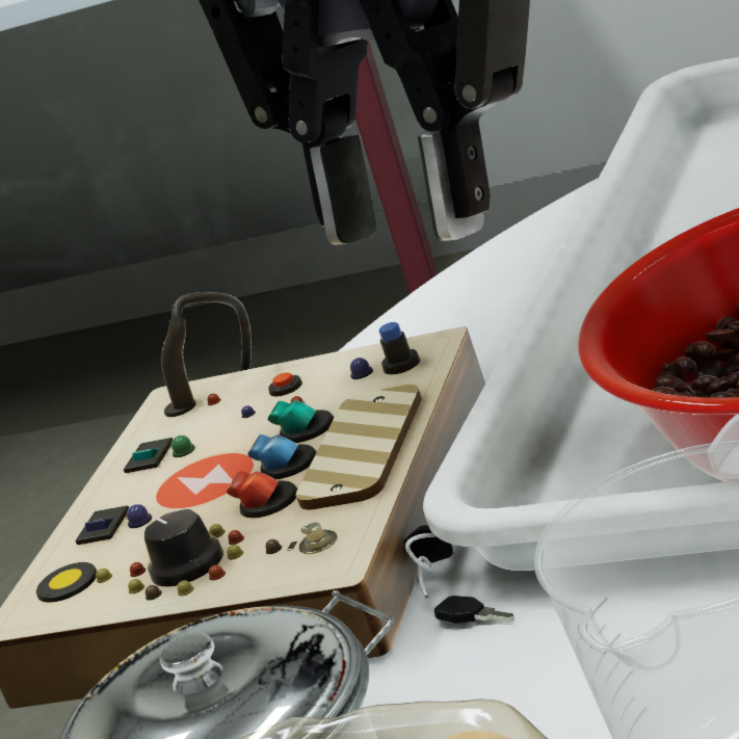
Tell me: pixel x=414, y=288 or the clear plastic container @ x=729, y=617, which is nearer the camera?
the clear plastic container @ x=729, y=617
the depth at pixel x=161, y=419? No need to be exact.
79 centimetres
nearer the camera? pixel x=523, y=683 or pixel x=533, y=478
pixel x=523, y=683
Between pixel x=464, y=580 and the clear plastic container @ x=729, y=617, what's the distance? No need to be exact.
23 centimetres
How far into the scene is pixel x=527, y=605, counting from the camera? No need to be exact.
62 centimetres
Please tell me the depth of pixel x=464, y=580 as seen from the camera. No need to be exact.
65 centimetres
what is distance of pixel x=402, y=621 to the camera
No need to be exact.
64 centimetres
